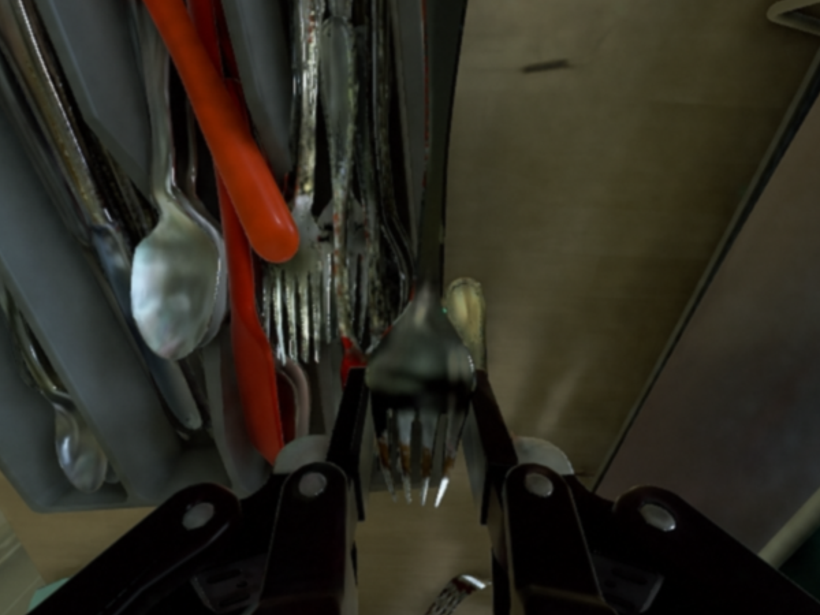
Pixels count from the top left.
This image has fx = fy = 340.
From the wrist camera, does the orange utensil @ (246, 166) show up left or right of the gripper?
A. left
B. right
A
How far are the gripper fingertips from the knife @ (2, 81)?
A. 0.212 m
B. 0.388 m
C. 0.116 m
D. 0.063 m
A
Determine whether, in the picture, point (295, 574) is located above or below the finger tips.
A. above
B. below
B
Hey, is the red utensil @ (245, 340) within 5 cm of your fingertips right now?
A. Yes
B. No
B
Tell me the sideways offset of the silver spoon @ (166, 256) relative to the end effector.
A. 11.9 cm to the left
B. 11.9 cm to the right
A
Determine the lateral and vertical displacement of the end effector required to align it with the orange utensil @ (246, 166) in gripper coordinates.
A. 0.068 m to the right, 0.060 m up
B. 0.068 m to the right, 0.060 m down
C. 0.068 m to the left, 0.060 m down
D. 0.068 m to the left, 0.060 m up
D
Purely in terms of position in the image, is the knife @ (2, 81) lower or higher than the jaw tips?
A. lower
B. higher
B
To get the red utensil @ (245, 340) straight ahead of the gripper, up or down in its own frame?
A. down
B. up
A
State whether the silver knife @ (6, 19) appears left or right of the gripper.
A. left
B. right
A
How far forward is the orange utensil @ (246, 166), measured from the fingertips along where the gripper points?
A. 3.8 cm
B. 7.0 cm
B
